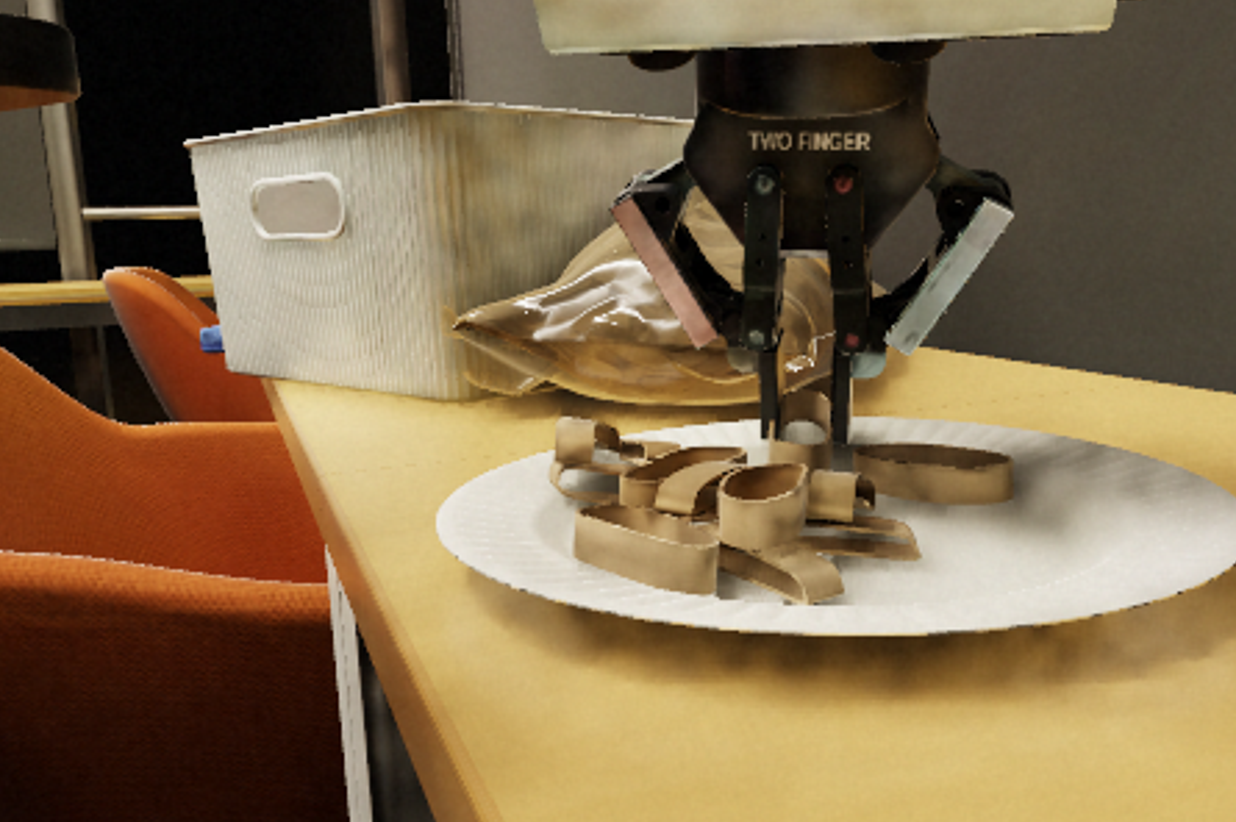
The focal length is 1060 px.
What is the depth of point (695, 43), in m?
0.255
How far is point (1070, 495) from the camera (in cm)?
33.5
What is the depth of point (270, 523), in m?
1.152
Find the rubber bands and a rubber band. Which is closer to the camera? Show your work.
Rubber bands: pixel (629, 545), depth ~ 27.1 cm
Rubber band: pixel (898, 473), depth ~ 35.7 cm
Compare the depths: 27.1 < 35.7
Answer: rubber bands
